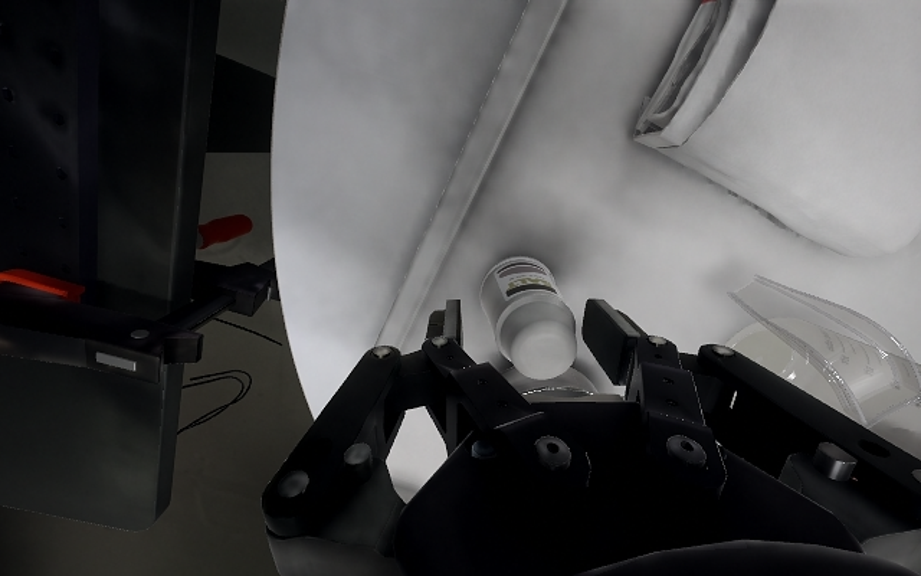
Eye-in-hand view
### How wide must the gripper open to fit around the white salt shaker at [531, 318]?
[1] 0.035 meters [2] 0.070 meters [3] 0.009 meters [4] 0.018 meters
1

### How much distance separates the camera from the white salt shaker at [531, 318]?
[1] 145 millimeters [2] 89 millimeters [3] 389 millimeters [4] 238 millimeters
1

